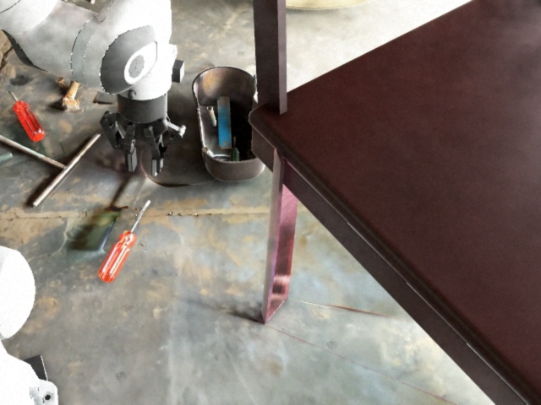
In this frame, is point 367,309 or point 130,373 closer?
point 130,373

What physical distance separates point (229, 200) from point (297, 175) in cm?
50.4

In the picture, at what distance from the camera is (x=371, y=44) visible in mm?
1591

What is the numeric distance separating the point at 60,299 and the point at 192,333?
0.217 metres

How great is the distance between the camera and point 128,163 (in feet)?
4.025

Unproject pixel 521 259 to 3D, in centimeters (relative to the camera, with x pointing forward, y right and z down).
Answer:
(73.7, 24.2, 5.5)

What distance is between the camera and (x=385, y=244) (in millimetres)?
744

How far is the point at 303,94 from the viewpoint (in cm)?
86.7

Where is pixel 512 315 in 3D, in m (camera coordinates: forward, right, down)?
(0.697, 0.221, 0.104)

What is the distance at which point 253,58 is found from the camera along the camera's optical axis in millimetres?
1550

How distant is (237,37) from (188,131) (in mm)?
285

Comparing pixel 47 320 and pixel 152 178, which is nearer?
pixel 47 320

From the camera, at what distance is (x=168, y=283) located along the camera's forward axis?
1.211m

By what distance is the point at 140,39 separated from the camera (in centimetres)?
97.8

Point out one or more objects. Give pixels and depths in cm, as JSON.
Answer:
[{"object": "red screwdriver", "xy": [28, 121], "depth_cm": 138.2}, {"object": "long orange screwdriver", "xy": [112, 266], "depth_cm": 119.6}]

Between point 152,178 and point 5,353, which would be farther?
point 152,178

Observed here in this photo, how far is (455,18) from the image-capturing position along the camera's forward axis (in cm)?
96.3

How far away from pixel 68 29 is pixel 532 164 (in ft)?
1.918
